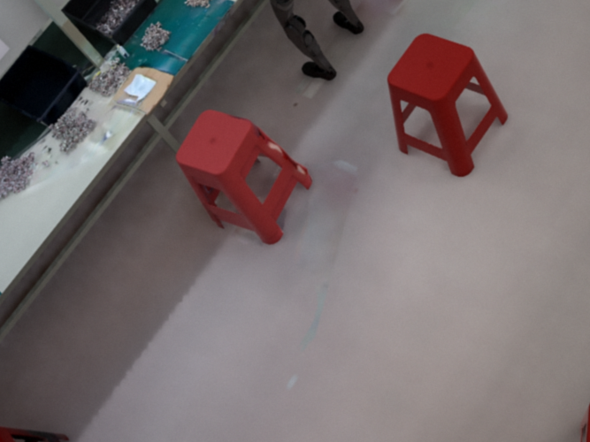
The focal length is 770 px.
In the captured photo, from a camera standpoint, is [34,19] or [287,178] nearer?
[34,19]

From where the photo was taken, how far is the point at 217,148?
10.614 feet

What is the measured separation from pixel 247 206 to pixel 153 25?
91.8 centimetres

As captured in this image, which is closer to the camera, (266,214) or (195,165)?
(195,165)

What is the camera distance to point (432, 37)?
125.12 inches

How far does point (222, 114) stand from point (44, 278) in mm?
1229

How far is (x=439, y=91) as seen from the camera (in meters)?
3.04

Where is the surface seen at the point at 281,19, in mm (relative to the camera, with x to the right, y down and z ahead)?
(-62, -943, 3591)

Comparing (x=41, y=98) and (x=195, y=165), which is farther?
(x=41, y=98)

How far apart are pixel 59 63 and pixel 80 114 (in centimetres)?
32.0

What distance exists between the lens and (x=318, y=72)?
3883 millimetres

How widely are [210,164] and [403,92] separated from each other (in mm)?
849

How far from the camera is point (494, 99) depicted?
10.810ft

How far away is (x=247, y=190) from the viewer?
10.841ft

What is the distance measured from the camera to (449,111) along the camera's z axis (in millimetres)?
3089

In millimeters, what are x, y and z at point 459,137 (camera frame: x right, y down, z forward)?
(682, -347, 3210)

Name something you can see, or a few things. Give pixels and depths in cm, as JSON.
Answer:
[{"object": "black plastic crate", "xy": [103, 14], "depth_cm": 361.7}, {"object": "black bin", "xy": [23, 89], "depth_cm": 357.6}, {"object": "red plastic stool", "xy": [277, 213], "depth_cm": 351.3}]

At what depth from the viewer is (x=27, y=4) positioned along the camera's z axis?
3.09 meters
